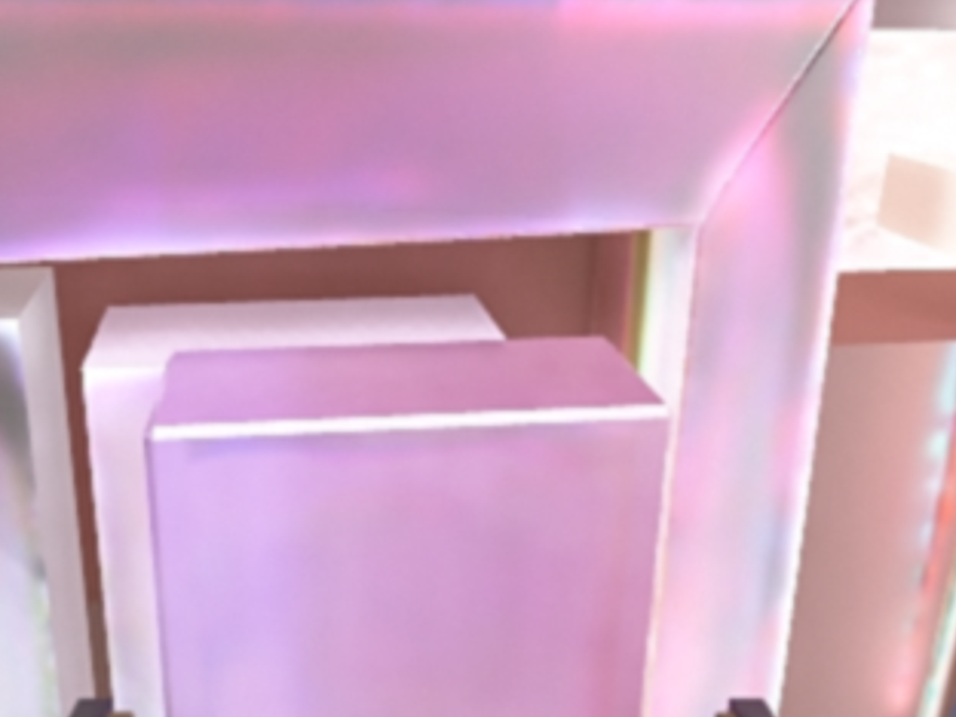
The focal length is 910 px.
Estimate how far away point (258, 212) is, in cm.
13.1
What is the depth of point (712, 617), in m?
0.161
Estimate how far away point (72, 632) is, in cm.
16.9
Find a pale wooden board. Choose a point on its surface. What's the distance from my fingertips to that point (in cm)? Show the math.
Where the fingertips would meet: at (416, 701), depth ≈ 13.1 cm
Pale wooden board: at (461, 626), depth ≈ 12.5 cm
Ahead = object depth - fingertip depth = 12.5 - 13.1 = -0.6 cm
Right of the fingertips ≈ 0.6 cm
Down from the fingertips ≈ -1.3 cm
Total distance = sqrt(ahead^2 + right^2 + down^2) = sqrt((-0.6)^2 + 0.6^2 + (-1.3)^2) = 1.6 cm
